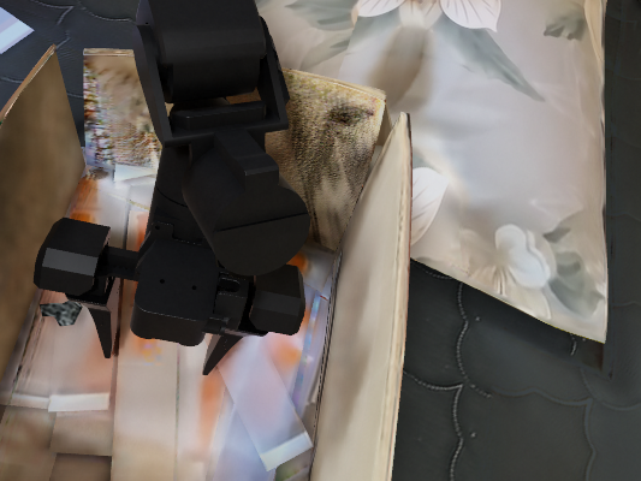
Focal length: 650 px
**Depth-wise, the plastic strip located at (9, 29) or the small crumpled scrap located at (72, 312): which comes first? Format: JSON**
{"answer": "small crumpled scrap"}

**which of point (278, 476) and point (0, 205) does the camera see from farther away
Format: JSON**
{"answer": "point (278, 476)"}

**From the camera, how far is point (556, 421), in centimeters? Format: JSON**
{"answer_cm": 62.2}

**Let me know the depth of point (205, 126). (Unit: centimeters) Format: JSON**
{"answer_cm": 37.2}

**Depth to point (243, 156), please. (Unit: centimeters) Format: JSON**
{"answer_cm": 34.8}

**How far away does point (345, 468) sit from the point where this was shot, in centimeters? Format: JSON**
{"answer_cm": 39.8}

